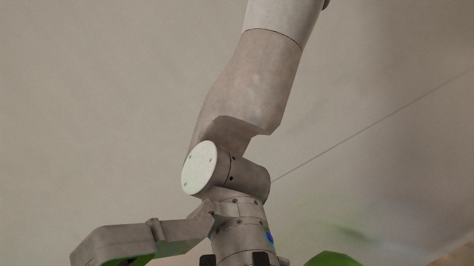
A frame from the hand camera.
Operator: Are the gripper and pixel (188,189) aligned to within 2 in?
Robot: No
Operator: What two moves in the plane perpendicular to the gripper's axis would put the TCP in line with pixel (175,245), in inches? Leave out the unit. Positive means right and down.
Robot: -1.6, 1.7
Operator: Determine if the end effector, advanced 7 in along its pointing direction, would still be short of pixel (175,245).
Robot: No
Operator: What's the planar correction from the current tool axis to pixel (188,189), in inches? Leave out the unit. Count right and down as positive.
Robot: -1.5, 2.0
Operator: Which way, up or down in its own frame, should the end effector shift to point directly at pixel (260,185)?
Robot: down
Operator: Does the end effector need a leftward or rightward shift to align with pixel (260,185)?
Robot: right
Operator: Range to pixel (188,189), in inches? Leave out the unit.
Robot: 14.2
